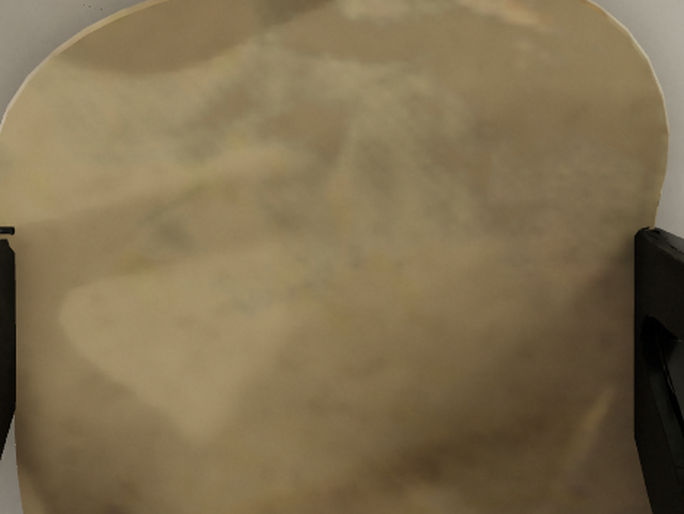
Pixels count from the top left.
The actual distance between the surface at 568,184 and the surface at 273,86 is close to 0.045 metres.
The surface at 366,273 is at a depth of 0.087 metres.
From the lens, the surface at 568,184 is about 0.084 metres away.
The camera is separated from the surface at 531,237 by 0.085 metres.
